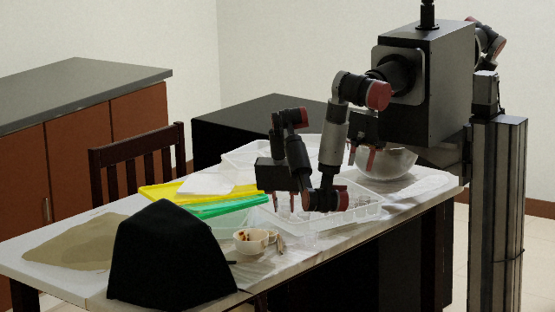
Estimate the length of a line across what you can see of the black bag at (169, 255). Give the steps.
Physical size ≈ 30.8 cm
Opposite edges: (113, 245), (228, 266)
Size in pixels = sqrt((228 - 113)^2 + (266 - 245)^2) = 117 px
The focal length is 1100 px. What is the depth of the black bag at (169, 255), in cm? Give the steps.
Depth = focal length * physical size / size in pixels = 1100 * 30.8 / 117 = 289.6 cm
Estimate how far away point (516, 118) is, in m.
3.016
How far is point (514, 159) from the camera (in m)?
2.987
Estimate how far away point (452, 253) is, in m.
4.579
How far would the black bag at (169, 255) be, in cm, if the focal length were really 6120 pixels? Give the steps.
Depth = focal length * physical size / size in pixels = 6120 * 30.8 / 117 = 1611.1 cm
